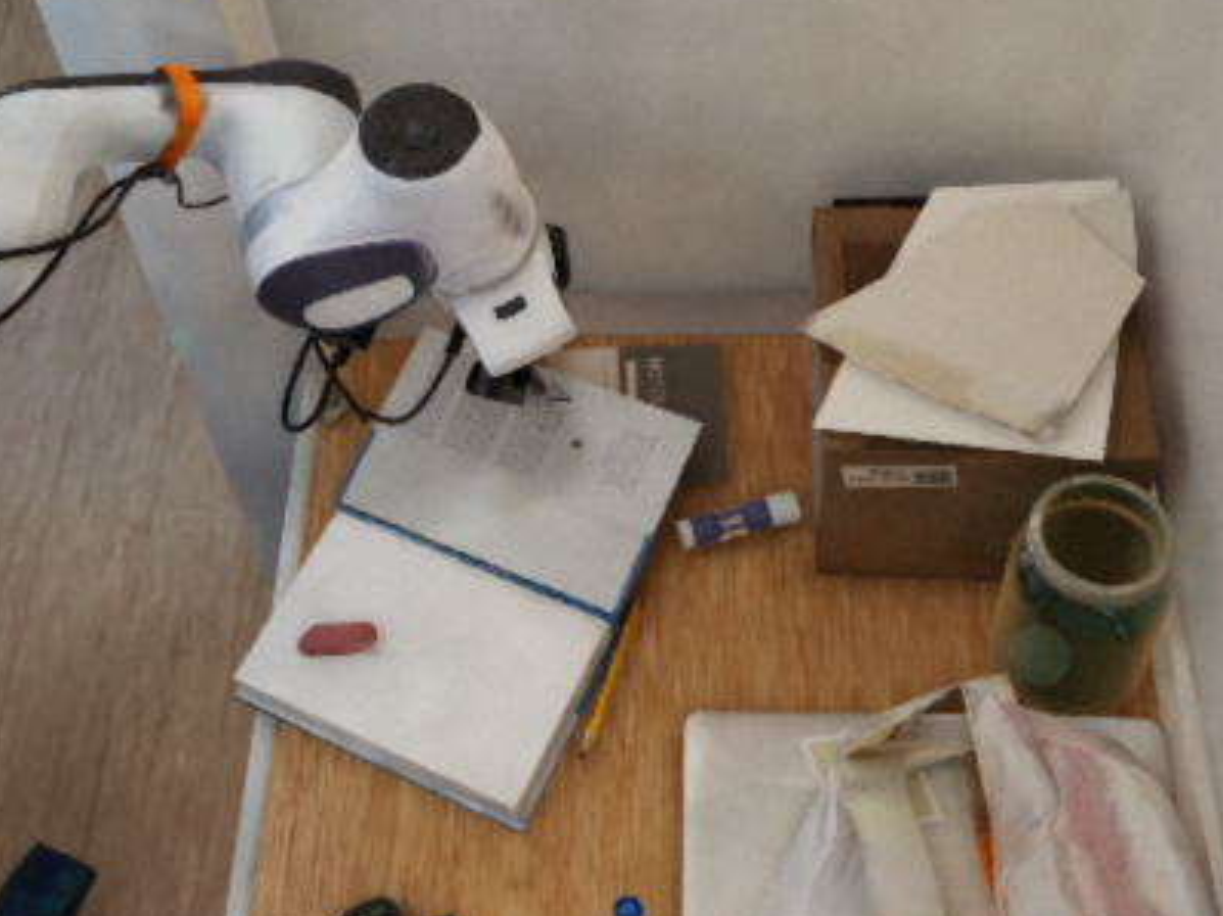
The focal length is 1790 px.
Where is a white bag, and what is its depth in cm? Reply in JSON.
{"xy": [1062, 791], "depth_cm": 111.1}
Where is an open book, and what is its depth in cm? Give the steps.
Position in the image: (507, 482)
Endpoints: (373, 765), (567, 376)
Apparent size = √((567 - 373)² + (765 - 376)²) = 435 px
Real size ≈ 32.0 cm
Distance from the camera = focal length · real size / apparent size = 1790 · 32.0 / 435 = 131.7 cm
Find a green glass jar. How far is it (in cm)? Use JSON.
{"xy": [1043, 647], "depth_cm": 115.1}
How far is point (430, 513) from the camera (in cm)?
133.4
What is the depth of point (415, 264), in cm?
107.8
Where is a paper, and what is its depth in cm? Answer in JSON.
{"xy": [997, 286], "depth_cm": 120.9}
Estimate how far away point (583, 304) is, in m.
1.487
